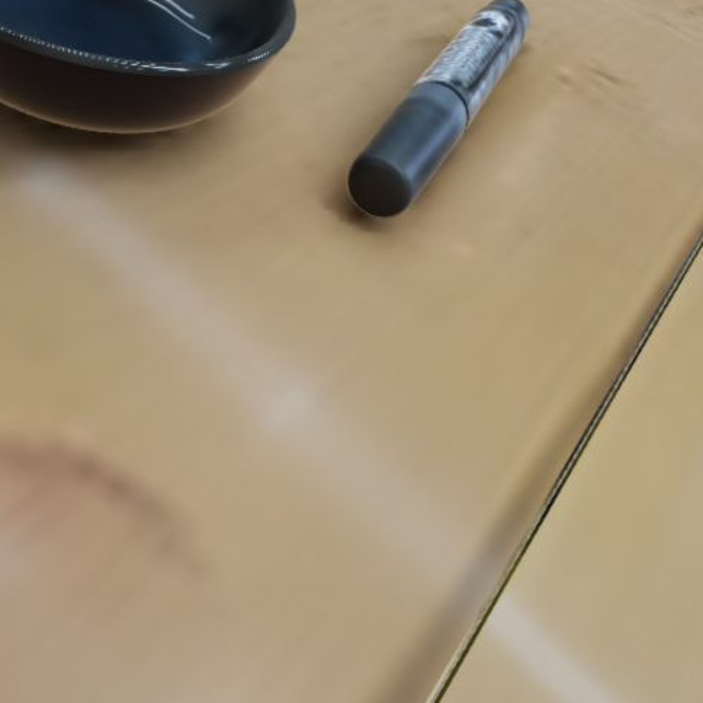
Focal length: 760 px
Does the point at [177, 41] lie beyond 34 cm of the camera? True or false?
false
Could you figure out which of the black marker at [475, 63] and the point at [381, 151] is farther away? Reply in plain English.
Probably the black marker at [475, 63].
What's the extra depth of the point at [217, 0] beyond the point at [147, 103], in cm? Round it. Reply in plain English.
Approximately 5 cm.
